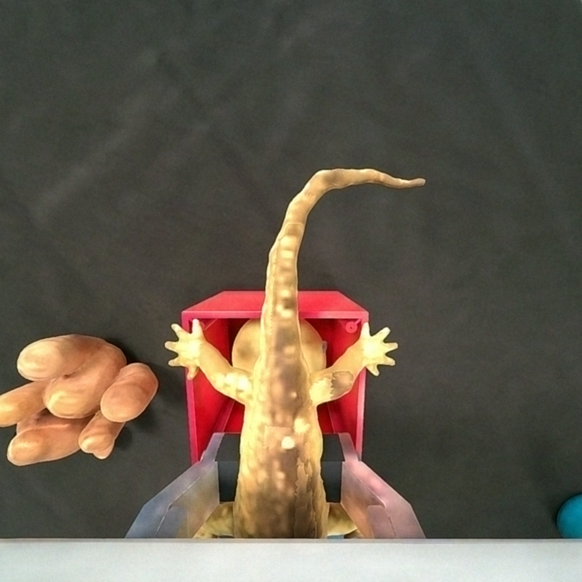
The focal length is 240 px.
Operator: the camera and the surface at x=288, y=242 more than 0.19 m apart?
Robot: no
Operator: So how far away from us is the lumpy orange-brown toy at pixel x=90, y=391 in this picture? Round it. Reply in plain English.
Robot: About 0.18 m from the camera.
Operator: Depth to the surface at x=299, y=469, please. Round it. Reply in plain English.
Robot: 0.08 m from the camera.
Operator: Report the depth value at the yellow toy lizard at pixel x=267, y=436. Round it. Reply in plain English.
Robot: 0.08 m or so.
